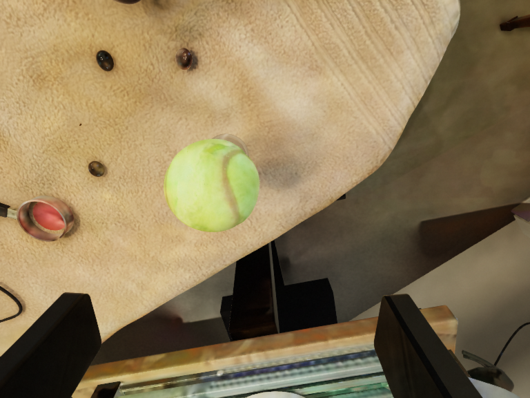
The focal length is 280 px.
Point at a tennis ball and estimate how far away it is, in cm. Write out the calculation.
Location: (213, 186)
Edge pixels: (178, 152), (245, 219)
Apparent span = √((245 - 178)² + (219 - 152)²) = 95 px
Actual span ≈ 6.0 cm
Depth = focal length · actual span / apparent span = 280 · 6.0 / 95 = 17.7 cm
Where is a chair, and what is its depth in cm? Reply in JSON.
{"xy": [515, 23], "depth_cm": 87.7}
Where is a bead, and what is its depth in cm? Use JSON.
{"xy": [182, 59], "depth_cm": 23.0}
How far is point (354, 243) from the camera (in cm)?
125.2
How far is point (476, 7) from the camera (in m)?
0.907
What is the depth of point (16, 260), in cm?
31.5
